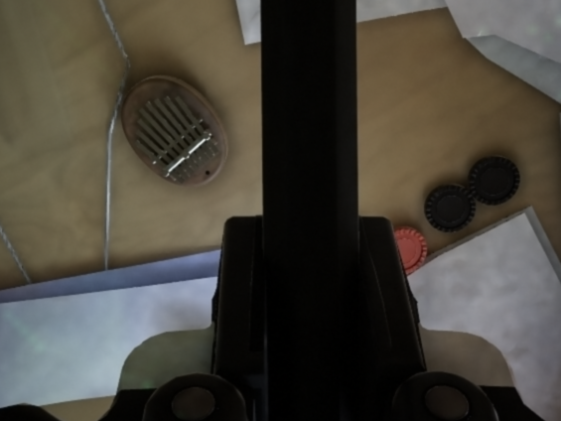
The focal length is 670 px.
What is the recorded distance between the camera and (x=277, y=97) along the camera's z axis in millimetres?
99

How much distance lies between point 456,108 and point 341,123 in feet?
1.098

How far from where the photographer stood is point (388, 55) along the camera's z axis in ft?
1.326

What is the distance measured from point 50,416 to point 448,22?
1.219 feet

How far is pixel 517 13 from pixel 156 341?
322 millimetres

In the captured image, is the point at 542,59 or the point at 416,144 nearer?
the point at 542,59

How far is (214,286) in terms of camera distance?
1.447 ft

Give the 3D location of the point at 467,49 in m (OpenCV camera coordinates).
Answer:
(0.112, -0.097, 0.403)

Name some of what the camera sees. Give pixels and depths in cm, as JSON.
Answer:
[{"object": "brown thumb piano", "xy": [179, 118], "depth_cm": 39.4}, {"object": "black disc", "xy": [490, 184], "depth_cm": 42.3}]

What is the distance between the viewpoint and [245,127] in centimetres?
41.9

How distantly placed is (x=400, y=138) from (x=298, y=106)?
1.091 feet

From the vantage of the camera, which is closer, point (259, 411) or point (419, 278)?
point (259, 411)

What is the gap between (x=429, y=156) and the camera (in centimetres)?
42.3

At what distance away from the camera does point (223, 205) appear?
0.435 metres

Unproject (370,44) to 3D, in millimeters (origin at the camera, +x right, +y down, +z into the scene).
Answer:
(54, -100, 402)

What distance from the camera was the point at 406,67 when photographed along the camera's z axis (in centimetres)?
40.6

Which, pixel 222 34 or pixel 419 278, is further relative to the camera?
pixel 419 278

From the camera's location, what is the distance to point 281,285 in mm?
98
